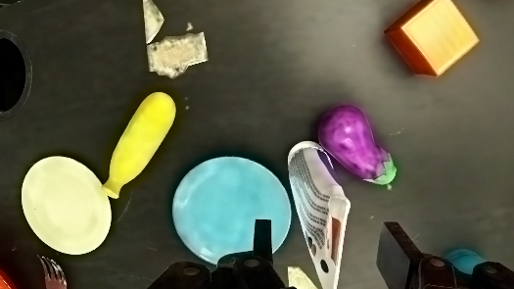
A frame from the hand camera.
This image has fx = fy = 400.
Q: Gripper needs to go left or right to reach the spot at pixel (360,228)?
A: In this image, the spot at pixel (360,228) sits on the gripper's right.
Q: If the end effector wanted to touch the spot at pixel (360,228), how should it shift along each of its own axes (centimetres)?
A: In the end effector's own frame, reaching the spot at pixel (360,228) takes a move of 5.9 cm to the right, 6.6 cm down and 16.0 cm forward.
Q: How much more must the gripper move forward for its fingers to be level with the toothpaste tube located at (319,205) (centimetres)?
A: Along the gripper's pointing direction, the toothpaste tube located at (319,205) lies ahead of the fingertips by 2.3 cm.
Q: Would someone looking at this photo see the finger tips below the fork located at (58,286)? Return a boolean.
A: False.
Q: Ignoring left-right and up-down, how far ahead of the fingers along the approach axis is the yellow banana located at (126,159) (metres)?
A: In the pointing direction, the distance still to close between the jaws and the yellow banana located at (126,159) is 0.132 m.
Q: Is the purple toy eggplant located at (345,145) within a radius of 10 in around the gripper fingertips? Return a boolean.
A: true
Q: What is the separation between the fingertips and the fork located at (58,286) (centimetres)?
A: Straight-line range from the fingertips to the fork located at (58,286): 32.1 cm.
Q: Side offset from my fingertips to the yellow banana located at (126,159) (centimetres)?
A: Laterally, the yellow banana located at (126,159) lies away from the gripper tips by 13.4 cm to the left.
